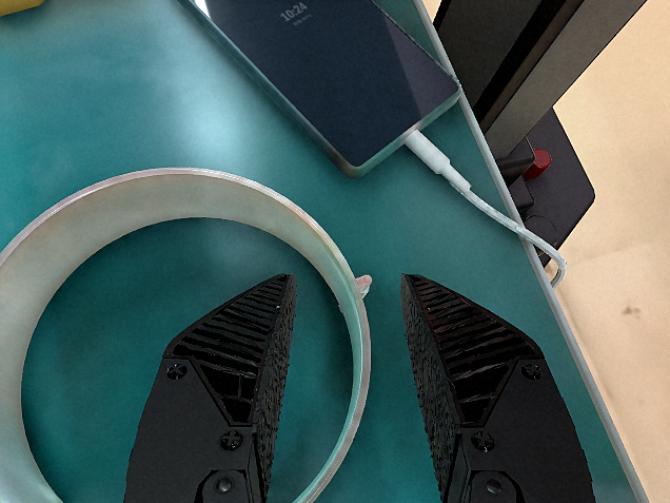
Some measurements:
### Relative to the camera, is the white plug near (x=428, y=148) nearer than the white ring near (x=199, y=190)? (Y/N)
N.

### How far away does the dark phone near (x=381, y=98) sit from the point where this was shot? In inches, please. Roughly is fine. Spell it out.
Nine inches.

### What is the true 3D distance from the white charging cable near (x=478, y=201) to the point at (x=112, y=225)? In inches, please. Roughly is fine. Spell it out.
Six inches.

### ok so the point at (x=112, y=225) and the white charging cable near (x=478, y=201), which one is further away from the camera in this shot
The white charging cable near (x=478, y=201).

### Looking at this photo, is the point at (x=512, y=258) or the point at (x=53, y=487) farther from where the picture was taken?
The point at (x=512, y=258).

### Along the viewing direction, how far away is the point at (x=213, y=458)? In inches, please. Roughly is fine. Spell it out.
Four inches.

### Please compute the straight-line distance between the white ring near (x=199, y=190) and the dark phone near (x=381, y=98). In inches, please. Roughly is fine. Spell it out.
Four inches.

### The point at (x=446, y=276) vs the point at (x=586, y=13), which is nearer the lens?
The point at (x=446, y=276).

